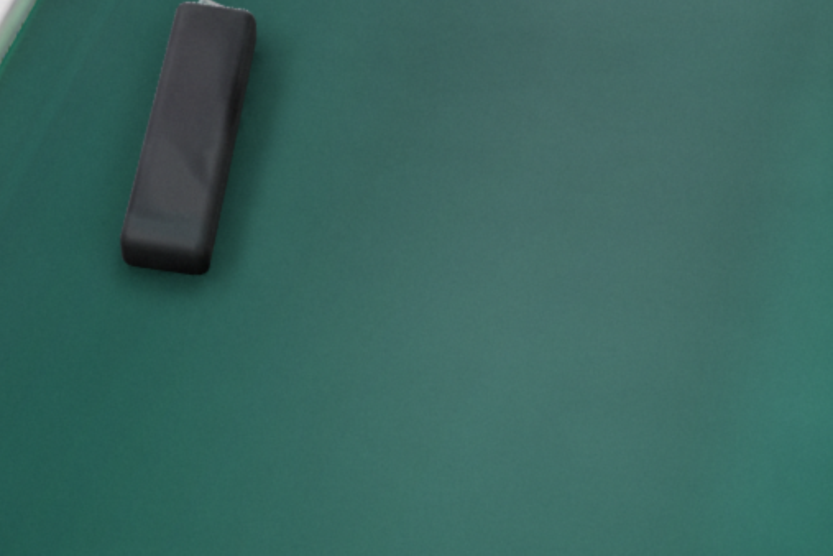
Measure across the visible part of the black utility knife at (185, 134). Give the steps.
Real span ≈ 2.4 cm
Endpoints: (146, 126), (234, 145)
Span in the image = √((234 − 146)² + (145 − 126)²) = 90 px
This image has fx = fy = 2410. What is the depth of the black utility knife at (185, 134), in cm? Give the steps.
Depth = focal length × real span / span in the image = 2410 × 2.4 / 90 = 64.3 cm
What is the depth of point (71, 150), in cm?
65.2
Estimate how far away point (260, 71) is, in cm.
68.4
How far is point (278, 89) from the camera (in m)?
0.68
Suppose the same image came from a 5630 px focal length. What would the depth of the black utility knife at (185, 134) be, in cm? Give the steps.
Depth = focal length × real span / span in the image = 5630 × 2.4 / 90 = 150.1 cm
